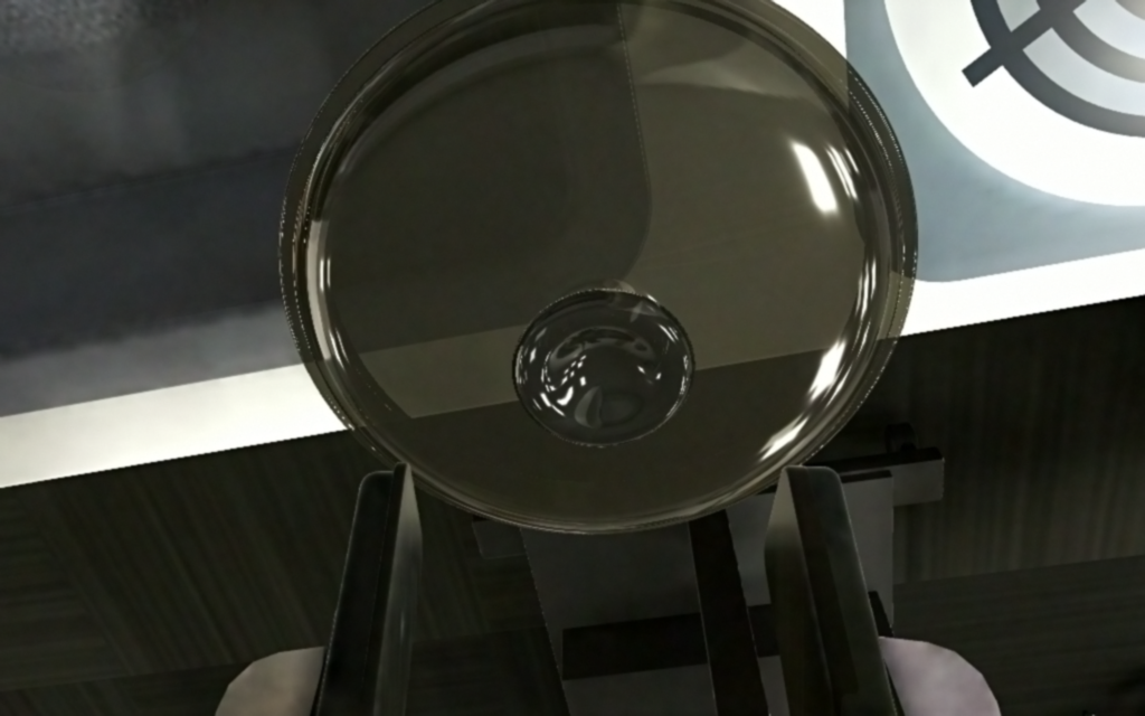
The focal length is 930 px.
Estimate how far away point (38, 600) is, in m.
1.431
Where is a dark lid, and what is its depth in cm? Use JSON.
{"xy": [471, 264], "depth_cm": 15.7}
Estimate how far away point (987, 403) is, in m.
1.237
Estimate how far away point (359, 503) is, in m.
0.123
